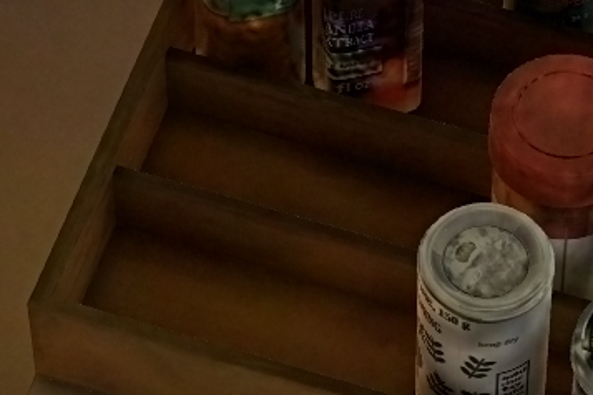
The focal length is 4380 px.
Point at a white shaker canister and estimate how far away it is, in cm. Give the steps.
Pixel: (490, 277)
Opposite edges: (417, 315), (549, 321)
Size in pixels = sqrt((549 - 417)^2 + (321 - 315)^2) = 132 px
Physical size ≈ 4.8 cm
Depth = focal length * physical size / size in pixels = 4380 * 4.8 / 132 = 159.3 cm
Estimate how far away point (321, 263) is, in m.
1.68
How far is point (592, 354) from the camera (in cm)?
158.3
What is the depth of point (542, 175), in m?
1.59
